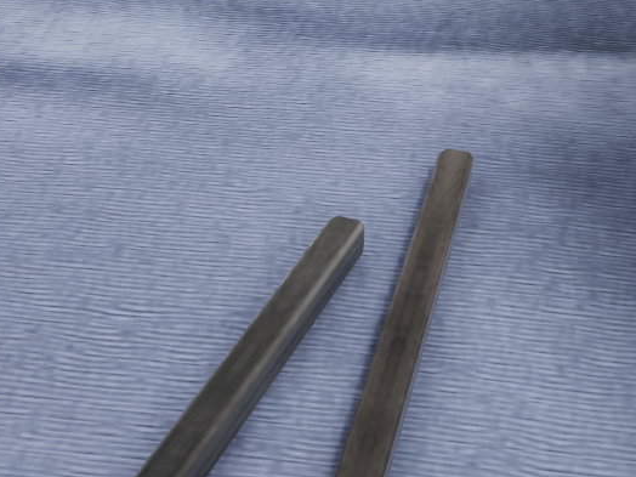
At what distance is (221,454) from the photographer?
16.4cm

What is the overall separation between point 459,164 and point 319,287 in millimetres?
41

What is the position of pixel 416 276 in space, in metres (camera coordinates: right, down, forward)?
(0.015, 0.006, 0.187)

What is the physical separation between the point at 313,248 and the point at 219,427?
0.135 ft

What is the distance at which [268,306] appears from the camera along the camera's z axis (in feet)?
0.595

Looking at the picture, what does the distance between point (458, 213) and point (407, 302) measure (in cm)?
2.7

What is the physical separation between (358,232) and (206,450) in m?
0.052

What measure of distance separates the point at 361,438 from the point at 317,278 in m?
0.035

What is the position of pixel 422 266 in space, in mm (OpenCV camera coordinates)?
(16, 4, 189)

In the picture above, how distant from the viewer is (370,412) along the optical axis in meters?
0.162

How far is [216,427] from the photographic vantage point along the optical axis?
6.34 inches

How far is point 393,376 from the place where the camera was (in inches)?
6.62

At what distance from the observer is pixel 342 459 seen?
15.6 centimetres

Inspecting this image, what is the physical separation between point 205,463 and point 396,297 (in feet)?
0.131

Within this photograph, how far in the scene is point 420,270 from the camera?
188mm

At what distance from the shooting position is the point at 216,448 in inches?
6.36

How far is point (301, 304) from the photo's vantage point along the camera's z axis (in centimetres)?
18.2

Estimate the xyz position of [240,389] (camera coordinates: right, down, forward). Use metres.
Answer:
(-0.010, 0.020, 0.167)
